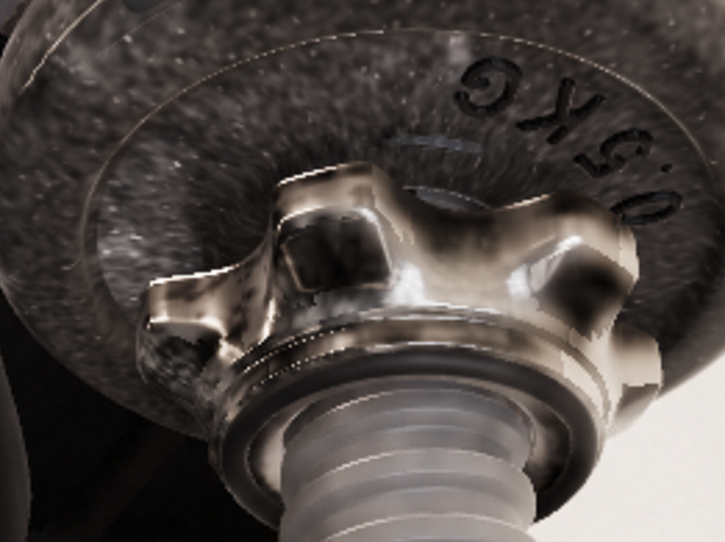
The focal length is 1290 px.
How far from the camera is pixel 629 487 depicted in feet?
1.107

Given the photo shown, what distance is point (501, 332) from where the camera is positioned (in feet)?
0.381

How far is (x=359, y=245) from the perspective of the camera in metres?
0.114

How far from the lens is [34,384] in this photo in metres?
1.441

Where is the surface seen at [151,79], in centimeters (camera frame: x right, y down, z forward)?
(-2.0, -1.8, 11.8)

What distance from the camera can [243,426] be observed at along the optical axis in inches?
4.73

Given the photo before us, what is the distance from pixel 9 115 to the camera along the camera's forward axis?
0.125 metres

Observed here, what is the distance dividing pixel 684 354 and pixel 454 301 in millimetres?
52

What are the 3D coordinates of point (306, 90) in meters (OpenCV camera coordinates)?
(-0.005, -0.017, 0.123)

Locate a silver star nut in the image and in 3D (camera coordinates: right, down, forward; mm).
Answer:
(512, 290), at (14, 2, 117)

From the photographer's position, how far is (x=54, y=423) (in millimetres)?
1479

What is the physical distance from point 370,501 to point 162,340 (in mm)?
27

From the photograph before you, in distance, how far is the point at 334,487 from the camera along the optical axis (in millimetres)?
115
